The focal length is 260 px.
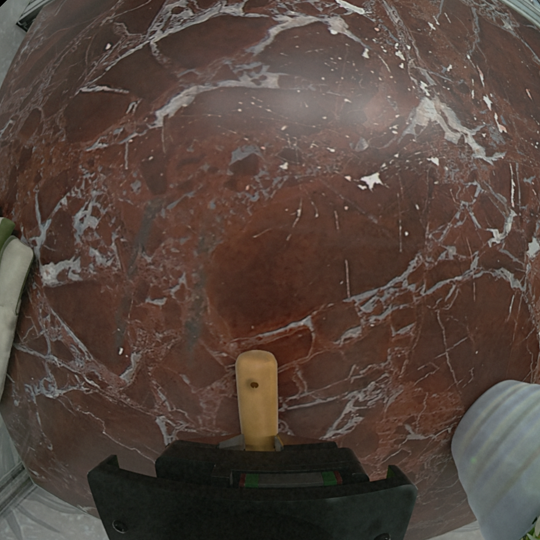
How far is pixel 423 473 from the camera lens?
15.6 centimetres

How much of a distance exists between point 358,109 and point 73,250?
0.701 feet

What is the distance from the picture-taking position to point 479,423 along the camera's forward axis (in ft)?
0.409

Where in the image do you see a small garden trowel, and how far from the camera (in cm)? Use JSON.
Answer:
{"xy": [255, 419], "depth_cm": 12.6}

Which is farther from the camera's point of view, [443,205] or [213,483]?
[443,205]

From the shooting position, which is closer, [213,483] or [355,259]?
[213,483]

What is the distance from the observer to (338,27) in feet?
0.430

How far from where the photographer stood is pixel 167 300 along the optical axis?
152 millimetres

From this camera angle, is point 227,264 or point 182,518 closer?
point 182,518

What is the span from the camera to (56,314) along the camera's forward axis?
158 mm

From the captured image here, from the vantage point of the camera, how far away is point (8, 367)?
168mm

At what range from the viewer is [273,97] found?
0.456 ft

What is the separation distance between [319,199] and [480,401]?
197 millimetres

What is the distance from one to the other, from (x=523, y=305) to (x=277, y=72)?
0.252 m

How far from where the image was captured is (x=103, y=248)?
0.151 m

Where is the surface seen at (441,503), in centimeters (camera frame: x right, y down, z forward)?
(18.4, 24.9, 15.9)

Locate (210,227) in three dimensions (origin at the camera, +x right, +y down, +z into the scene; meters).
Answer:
(-0.034, -0.024, 0.147)

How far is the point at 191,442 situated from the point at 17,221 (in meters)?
0.231
